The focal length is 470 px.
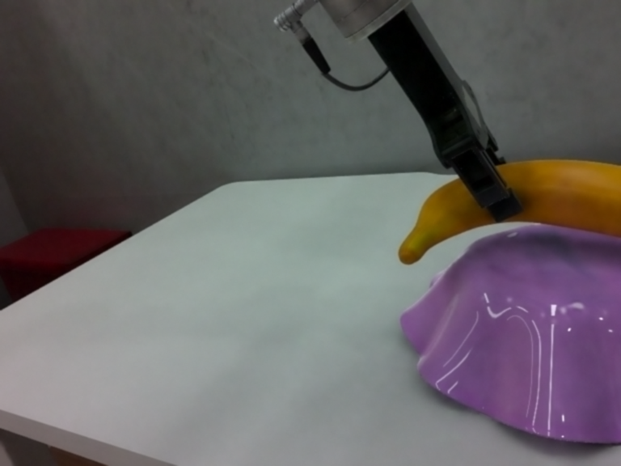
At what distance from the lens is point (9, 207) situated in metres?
1.32

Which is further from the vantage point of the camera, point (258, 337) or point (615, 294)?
point (258, 337)

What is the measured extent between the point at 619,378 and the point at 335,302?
23.6 cm

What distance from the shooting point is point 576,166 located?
30.2 cm

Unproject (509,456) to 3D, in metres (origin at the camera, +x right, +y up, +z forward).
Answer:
(0.108, -0.122, 0.257)

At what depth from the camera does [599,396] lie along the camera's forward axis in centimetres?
25.6

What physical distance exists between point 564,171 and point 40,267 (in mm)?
1060

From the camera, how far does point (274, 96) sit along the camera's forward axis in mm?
849

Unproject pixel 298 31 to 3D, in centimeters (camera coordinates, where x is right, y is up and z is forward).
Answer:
(-0.7, 12.6, 29.6)

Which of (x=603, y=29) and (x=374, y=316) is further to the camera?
(x=603, y=29)

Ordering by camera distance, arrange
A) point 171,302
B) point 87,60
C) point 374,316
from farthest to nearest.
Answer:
point 87,60, point 171,302, point 374,316

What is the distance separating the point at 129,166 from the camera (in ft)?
3.52

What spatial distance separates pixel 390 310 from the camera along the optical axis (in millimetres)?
413

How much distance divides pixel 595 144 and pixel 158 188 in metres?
0.84

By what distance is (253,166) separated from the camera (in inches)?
36.38

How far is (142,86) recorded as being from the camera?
0.97 metres

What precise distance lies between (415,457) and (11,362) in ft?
1.29

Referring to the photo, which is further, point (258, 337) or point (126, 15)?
point (126, 15)

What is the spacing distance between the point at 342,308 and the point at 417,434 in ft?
0.52

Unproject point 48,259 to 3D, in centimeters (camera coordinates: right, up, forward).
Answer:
(-57.5, -5.8, 104.0)

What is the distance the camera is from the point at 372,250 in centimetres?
53.3

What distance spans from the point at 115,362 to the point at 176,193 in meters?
0.66

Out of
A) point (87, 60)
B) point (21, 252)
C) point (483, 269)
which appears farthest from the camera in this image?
point (21, 252)
